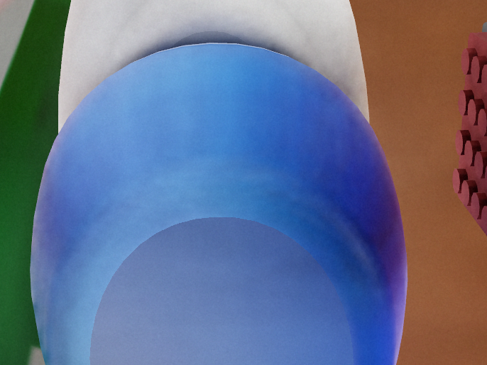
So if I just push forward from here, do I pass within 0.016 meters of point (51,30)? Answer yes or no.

no

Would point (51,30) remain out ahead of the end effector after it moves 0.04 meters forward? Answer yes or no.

yes

